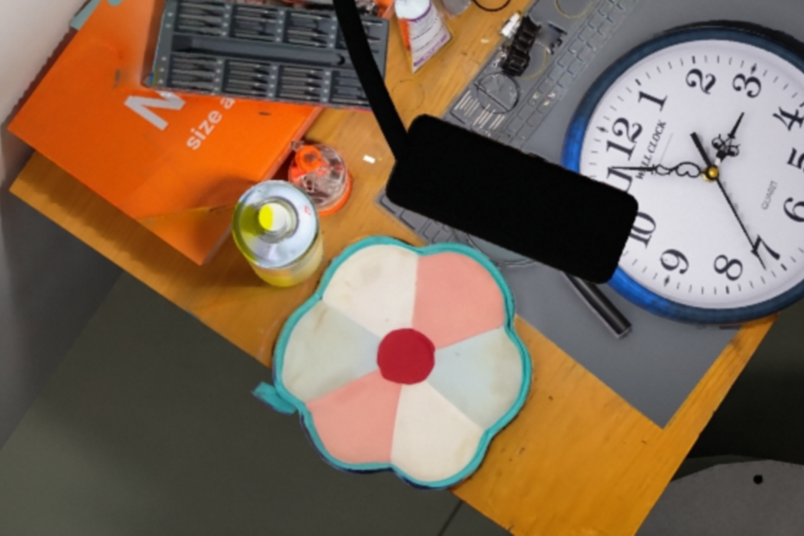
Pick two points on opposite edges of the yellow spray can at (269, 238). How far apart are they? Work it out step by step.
Physical size ≈ 6.4 cm
Endpoints: (242, 252), (318, 214)
Apparent size = √((318 − 242)² + (252 − 214)²) = 85 px
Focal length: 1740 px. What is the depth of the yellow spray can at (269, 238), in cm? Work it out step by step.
Depth = focal length × physical size ÷ apparent size = 1740 × 6.4 ÷ 85 = 131.0 cm
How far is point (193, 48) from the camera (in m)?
1.398
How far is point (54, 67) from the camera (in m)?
1.425
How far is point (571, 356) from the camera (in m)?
1.491
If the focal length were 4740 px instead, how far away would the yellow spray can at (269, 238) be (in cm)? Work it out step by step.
Depth = focal length × physical size ÷ apparent size = 4740 × 6.4 ÷ 85 = 356.9 cm
